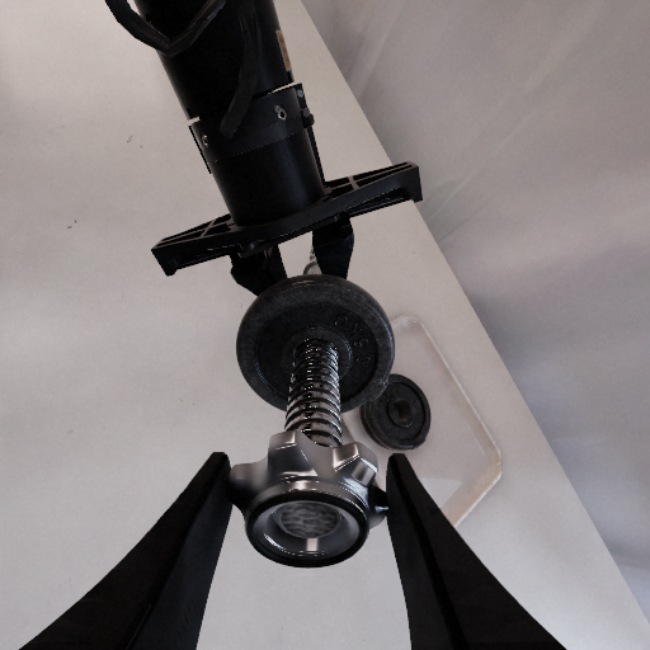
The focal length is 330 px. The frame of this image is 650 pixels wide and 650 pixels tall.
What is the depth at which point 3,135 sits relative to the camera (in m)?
0.376

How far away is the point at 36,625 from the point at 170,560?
310mm

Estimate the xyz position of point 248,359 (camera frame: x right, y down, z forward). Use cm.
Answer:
(-4.4, 2.0, 18.9)

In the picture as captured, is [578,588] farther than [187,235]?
Yes

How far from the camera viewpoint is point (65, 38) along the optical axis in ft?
1.494

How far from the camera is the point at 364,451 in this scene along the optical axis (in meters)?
0.103

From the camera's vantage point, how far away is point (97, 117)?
0.430 meters

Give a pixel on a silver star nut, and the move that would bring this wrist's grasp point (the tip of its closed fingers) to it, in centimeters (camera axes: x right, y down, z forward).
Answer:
[348,465], offset (1.3, -1.3, -2.1)

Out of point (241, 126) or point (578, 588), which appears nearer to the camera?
point (241, 126)

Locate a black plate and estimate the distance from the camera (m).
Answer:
(271,339), 0.185 m

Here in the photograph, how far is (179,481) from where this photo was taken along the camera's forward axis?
1.052ft

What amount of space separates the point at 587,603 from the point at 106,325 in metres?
0.709

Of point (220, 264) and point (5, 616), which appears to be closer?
point (5, 616)

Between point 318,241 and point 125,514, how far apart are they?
0.301 m

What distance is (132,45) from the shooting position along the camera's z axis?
498 millimetres

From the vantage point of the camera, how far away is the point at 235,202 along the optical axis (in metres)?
0.174

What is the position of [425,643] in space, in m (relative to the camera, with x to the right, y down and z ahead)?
(0.024, 0.075, 0.077)

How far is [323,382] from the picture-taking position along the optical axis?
0.151 metres

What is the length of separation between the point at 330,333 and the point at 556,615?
1.753ft
